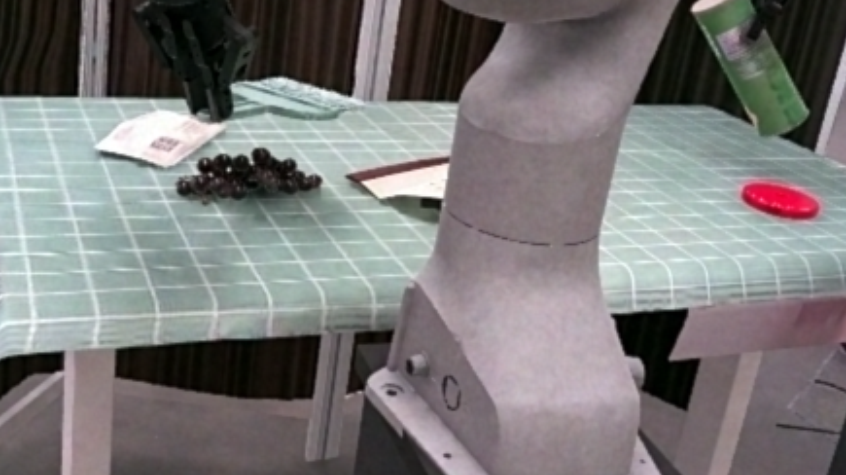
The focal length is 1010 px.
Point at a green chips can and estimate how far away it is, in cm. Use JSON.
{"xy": [738, 61], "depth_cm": 132.6}
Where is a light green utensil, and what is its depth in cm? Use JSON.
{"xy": [316, 100], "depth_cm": 102.0}
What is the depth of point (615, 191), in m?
1.254
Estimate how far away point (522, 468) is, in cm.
61.3
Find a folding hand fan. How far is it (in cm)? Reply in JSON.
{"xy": [415, 182], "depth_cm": 115.7}
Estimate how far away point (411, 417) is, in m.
0.678
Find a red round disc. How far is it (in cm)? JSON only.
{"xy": [800, 209], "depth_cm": 124.1}
